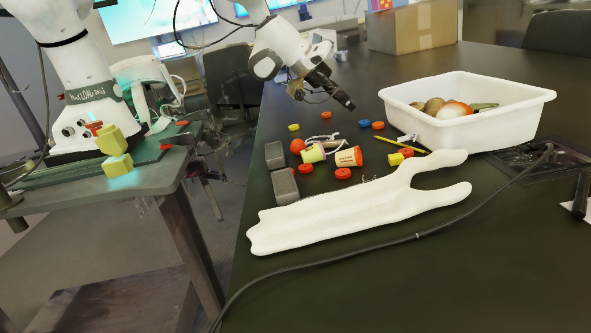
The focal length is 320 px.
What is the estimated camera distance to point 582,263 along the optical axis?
1.375 feet

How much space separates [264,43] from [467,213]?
0.655 meters

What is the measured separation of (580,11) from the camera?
1201 mm

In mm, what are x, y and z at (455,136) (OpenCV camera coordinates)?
(332, -62, 673)

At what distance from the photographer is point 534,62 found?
1.265 meters

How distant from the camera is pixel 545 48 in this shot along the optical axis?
1.390 meters

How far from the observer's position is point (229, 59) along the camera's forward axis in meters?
2.465

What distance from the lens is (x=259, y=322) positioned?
1.423ft

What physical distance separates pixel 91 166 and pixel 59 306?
2.807 feet

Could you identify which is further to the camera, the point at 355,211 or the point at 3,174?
the point at 3,174

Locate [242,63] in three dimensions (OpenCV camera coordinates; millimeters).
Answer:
(-409, -785, 2484)

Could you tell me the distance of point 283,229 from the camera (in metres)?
0.572

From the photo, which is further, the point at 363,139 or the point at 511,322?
the point at 363,139

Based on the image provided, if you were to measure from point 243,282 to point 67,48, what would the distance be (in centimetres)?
64.8

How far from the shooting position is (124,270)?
70.63 inches

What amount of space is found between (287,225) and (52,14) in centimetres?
63.9

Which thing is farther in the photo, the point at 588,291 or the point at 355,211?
the point at 355,211

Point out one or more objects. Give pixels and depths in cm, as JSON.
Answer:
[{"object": "white cloth", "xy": [340, 219], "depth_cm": 57.9}, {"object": "black cable", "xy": [459, 218], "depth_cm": 51.6}]
